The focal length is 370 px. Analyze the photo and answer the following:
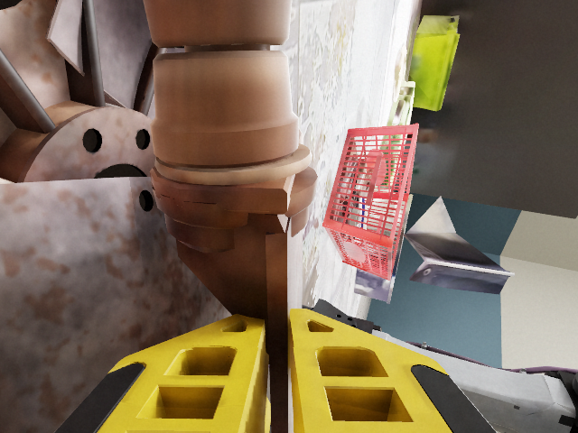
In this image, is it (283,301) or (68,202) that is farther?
(68,202)

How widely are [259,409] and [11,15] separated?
151mm

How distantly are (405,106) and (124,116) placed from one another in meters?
1.509

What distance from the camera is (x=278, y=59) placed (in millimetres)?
76

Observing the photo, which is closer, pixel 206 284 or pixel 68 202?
pixel 206 284

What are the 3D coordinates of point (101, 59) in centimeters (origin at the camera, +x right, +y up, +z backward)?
(-8.0, 6.7, -15.4)

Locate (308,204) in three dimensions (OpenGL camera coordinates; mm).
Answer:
(4, 3, -86)

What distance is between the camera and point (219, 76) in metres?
0.070

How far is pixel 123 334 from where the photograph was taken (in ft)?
0.485

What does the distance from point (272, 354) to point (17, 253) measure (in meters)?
0.094

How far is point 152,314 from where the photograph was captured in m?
0.162

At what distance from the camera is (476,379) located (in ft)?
1.334

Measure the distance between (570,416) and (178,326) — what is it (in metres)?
0.397

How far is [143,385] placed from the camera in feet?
0.195

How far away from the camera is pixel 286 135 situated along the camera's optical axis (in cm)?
8.0

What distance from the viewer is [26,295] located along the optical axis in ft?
0.393

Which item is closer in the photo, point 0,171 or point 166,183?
point 166,183
